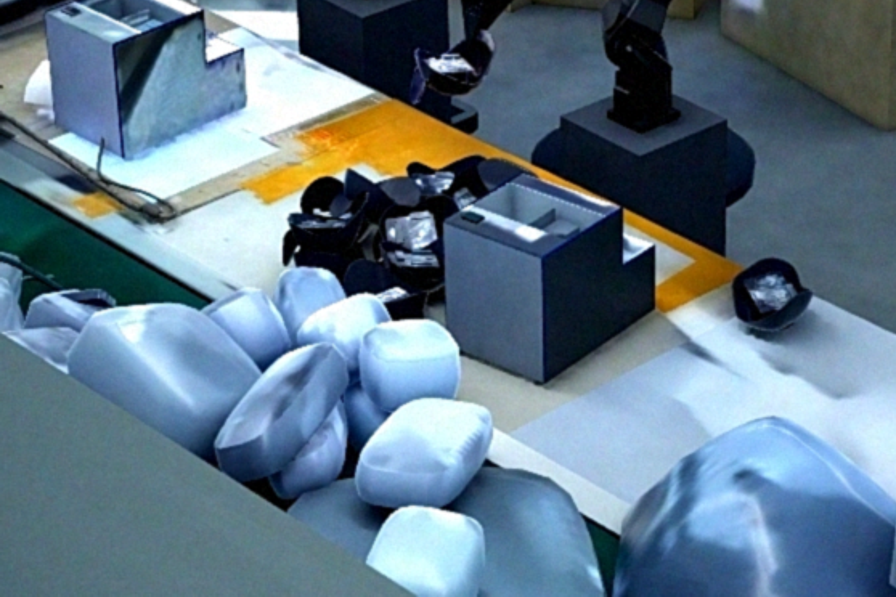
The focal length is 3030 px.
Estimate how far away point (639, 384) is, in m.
3.040
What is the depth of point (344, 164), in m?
3.469
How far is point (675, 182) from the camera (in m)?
3.548
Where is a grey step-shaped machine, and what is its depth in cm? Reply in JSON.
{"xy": [158, 52], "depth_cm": 346.2}
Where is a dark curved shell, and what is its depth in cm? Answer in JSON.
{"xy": [445, 87], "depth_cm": 340.4}
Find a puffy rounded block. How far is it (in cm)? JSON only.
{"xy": [434, 365], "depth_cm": 285.3}
